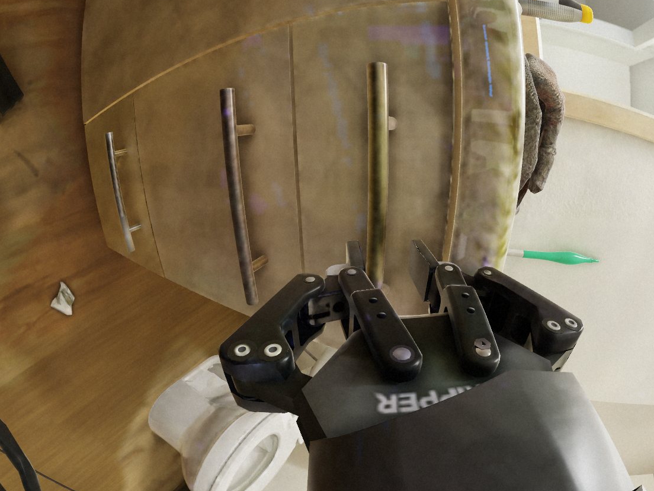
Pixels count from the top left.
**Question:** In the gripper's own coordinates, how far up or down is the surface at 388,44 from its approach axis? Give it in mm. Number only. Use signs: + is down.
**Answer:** -133

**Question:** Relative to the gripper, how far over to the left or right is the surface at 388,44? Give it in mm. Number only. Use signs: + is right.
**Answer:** 5

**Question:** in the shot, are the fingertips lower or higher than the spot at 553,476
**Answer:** higher

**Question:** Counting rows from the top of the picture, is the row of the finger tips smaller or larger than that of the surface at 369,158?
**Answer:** larger

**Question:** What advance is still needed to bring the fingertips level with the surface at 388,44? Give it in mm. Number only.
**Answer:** 36

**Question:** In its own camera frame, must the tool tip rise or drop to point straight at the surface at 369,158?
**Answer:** up

